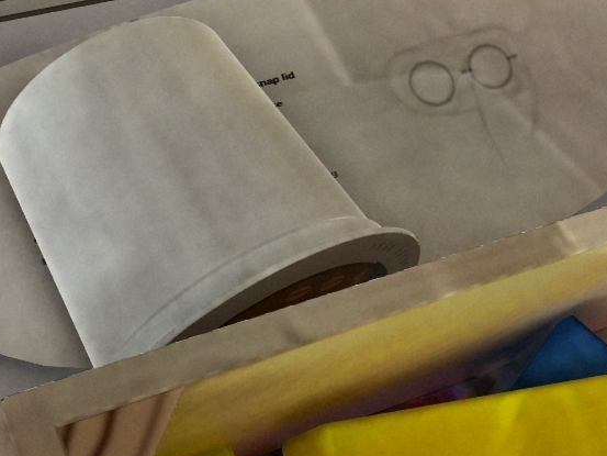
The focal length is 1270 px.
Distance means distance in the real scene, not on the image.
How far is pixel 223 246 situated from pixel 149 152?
0.055 feet

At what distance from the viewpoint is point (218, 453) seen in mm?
172

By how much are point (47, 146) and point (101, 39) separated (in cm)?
1.6

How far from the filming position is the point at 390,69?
0.225 m

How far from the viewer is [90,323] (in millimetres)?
166

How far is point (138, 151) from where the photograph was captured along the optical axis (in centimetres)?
16.4

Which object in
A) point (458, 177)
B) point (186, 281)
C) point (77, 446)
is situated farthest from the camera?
point (458, 177)

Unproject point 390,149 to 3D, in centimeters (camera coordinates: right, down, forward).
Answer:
(1.5, -1.3, 21.9)

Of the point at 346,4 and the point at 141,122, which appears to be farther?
the point at 346,4

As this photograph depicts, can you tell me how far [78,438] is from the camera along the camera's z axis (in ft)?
0.416

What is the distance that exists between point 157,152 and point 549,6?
10.4cm

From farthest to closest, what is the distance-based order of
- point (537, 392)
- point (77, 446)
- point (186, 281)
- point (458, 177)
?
point (458, 177)
point (537, 392)
point (186, 281)
point (77, 446)

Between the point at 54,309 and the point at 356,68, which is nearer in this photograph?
the point at 54,309

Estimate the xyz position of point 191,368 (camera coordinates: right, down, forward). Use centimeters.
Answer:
(-1.2, 1.5, 13.3)

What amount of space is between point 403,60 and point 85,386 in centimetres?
11.4

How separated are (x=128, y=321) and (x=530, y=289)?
51 millimetres

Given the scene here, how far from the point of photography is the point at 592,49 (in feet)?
0.779

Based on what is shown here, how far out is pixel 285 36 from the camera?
0.221 metres

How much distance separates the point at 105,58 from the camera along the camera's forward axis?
6.73 inches

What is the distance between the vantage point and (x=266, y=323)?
0.138 m

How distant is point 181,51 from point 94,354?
4.2 centimetres

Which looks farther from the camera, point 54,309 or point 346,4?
point 346,4

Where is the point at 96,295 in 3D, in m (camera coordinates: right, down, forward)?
(-0.027, 0.009, 0.164)
